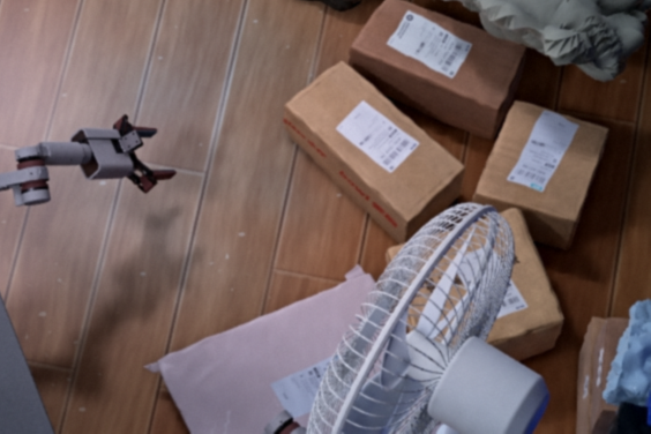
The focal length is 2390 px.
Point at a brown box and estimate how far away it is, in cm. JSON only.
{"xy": [548, 172], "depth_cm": 420.6}
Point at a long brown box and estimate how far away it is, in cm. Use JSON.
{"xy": [352, 109], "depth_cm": 426.3}
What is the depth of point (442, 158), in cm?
422.4
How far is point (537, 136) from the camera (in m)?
4.233
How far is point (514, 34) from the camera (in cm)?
411.1
